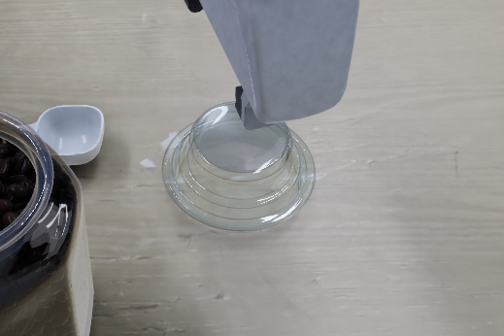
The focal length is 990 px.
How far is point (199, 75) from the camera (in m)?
0.693
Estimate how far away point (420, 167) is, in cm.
64.6
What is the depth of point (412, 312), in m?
0.575
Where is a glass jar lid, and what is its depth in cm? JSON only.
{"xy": [224, 158], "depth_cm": 58.7}
